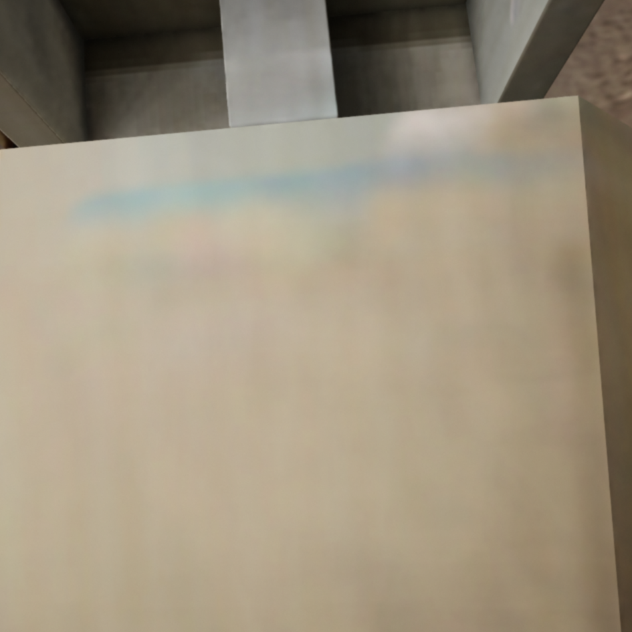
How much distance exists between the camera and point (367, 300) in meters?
0.063

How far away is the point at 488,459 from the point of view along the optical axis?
6.1cm

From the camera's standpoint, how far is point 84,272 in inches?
2.50

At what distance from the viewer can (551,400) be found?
62mm

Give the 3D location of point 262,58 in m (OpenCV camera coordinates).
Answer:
(-0.009, -0.043, 0.125)

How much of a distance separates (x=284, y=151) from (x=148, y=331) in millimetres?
19

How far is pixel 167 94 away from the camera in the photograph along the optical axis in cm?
14.9

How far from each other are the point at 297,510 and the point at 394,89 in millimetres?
109

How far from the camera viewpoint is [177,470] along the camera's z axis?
6.1cm

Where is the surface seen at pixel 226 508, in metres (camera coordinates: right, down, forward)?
(-0.007, 0.016, 0.061)

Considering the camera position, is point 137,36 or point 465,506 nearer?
point 465,506

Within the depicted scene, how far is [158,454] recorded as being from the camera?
0.201 feet

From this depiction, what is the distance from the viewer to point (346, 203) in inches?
2.54

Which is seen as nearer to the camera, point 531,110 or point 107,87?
point 531,110

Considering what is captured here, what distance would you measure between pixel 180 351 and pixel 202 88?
0.329 feet

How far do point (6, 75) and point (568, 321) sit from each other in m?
0.089

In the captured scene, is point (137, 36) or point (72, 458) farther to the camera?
point (137, 36)

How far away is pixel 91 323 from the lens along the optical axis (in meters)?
0.063

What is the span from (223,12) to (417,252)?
8.1 centimetres

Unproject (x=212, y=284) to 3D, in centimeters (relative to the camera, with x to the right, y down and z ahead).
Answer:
(-0.9, -0.3, 6.3)
